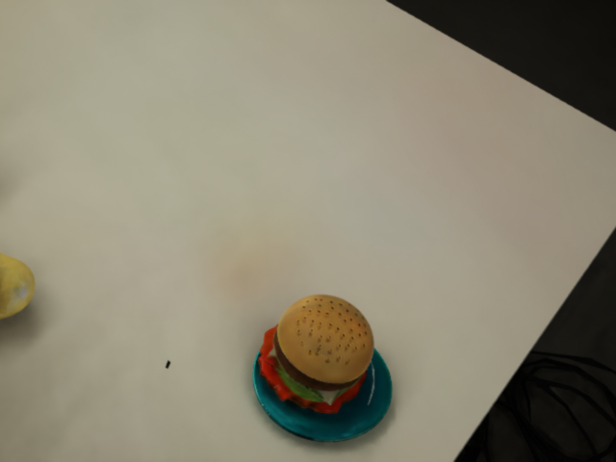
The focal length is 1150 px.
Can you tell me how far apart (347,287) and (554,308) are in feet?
0.552

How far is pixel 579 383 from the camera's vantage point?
1838mm

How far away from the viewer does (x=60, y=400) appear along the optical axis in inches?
30.49

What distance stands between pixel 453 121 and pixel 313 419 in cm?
34.8

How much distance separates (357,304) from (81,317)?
208 millimetres

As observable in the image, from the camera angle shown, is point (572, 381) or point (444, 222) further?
point (572, 381)

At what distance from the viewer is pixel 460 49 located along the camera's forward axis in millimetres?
1097

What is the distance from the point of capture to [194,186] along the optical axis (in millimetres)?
921

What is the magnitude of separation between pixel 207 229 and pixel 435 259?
0.184 m

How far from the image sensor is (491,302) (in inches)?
35.57

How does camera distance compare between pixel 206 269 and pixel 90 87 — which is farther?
pixel 90 87

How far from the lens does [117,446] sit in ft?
2.498

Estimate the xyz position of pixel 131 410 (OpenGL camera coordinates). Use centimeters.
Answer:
(-12.1, -12.2, -78.0)

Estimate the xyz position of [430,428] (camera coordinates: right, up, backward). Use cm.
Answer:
(8.7, -14.1, -81.8)

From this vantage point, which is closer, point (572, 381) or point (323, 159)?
point (323, 159)

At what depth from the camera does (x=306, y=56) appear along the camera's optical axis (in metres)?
1.048

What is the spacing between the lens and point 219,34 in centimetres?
104.4
